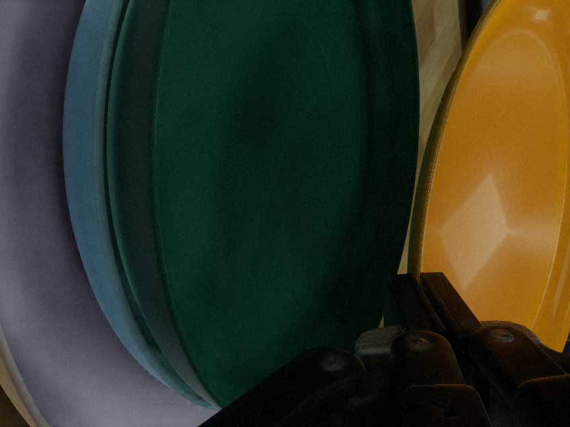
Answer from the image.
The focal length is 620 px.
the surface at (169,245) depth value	16.8 centimeters.
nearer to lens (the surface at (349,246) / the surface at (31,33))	The surface at (31,33).
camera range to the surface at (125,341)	16.1 centimeters.
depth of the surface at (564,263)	29.1 centimeters.
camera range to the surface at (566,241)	29.1 centimeters.
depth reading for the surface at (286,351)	23.5 centimeters.
